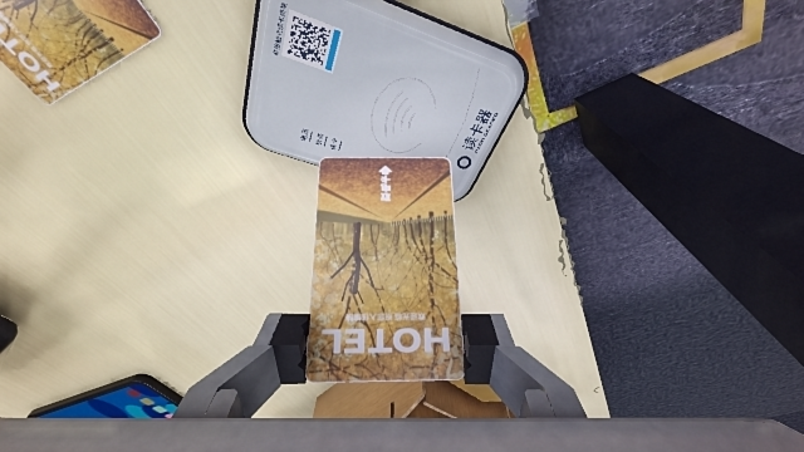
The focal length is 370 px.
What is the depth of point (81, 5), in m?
0.18
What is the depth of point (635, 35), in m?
0.85
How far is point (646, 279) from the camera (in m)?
1.30
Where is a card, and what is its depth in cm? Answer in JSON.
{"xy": [397, 320], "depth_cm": 13.1}
